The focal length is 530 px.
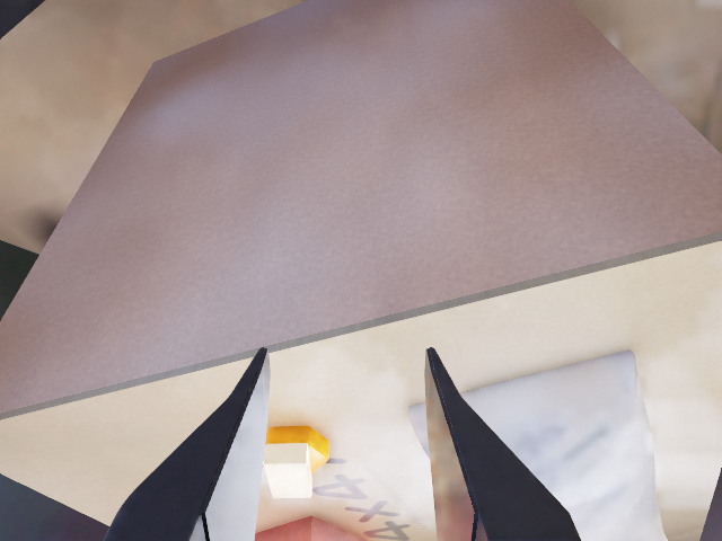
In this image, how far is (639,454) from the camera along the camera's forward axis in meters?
0.310

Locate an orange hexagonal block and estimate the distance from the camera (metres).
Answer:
[279, 436], 0.368 metres

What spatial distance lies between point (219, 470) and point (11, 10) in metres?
0.484

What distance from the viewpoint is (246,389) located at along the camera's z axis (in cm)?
16.2

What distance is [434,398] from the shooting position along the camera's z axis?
16.6 centimetres

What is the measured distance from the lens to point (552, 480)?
288mm

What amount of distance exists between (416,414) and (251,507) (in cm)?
20.3

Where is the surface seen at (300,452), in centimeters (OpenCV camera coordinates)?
(-4.1, 12.3, 35.6)

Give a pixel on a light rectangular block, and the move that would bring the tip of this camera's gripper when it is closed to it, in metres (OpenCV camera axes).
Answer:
[292, 459], offset (-0.041, 0.094, 0.166)

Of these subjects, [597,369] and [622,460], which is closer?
[622,460]

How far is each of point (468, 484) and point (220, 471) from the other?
0.203 feet

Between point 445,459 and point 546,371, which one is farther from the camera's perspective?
point 546,371

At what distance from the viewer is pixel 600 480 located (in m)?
0.290

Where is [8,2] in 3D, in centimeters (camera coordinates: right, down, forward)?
(-29.5, -22.5, 44.1)

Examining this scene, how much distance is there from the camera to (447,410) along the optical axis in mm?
153

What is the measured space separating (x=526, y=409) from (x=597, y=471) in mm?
50

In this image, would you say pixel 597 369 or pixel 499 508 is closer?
pixel 499 508

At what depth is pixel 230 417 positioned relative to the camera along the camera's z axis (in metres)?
0.150

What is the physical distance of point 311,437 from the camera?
0.372m
